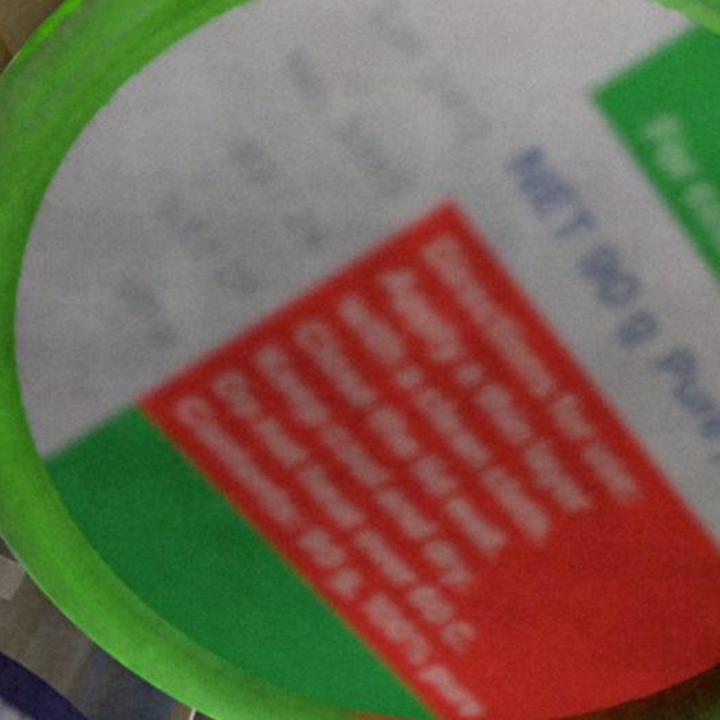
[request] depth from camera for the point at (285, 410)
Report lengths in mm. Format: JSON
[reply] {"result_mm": 79}
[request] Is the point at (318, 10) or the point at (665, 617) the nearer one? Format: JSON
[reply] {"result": "point at (318, 10)"}
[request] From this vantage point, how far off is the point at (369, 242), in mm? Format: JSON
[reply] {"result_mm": 72}
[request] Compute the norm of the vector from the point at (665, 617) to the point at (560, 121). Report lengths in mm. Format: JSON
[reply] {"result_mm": 39}
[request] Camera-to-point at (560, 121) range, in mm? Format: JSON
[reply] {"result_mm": 66}
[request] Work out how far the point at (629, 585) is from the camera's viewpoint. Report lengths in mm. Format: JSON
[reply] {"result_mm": 84}
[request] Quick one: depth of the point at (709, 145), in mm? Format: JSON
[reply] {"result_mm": 66}
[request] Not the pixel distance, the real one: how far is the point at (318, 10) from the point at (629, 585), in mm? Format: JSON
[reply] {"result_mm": 47}
